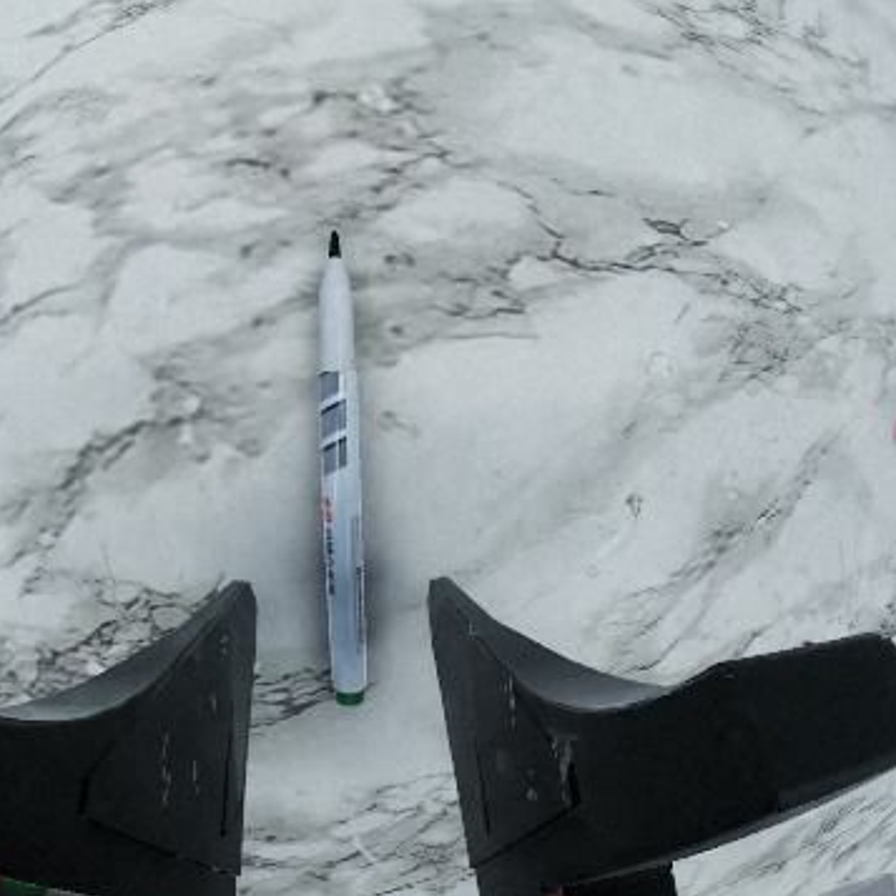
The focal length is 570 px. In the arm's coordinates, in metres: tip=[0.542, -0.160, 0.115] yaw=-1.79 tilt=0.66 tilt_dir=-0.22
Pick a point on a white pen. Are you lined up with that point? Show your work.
White pen: at (337, 583)
Spot straight below the gripper: (338, 560)
Error right in the image ≈ -0.001 m
Error up in the image ≈ -0.006 m
Image right, in the arm's axes = (cos(yaw), sin(yaw)) = (cos(-1.79), sin(-1.79)) = (-0.217, -0.976)
Image up, in the arm's axes = (-sin(yaw), cos(yaw)) = (0.976, -0.217)
Move = error right · image right + error up · image up = -0.001 · (-0.217, -0.976) + (-0.006) · (0.976, -0.217) = (-0.006, 0.002) m
Target = tip + move = (0.542, -0.160) + (-0.006, 0.002) = (0.536, -0.158) m
Distance to move = √((-0.006)² + 0.002²) = 0.006 m
Lined up (within 0.02 m)? 0.006 < 0.02, so yes
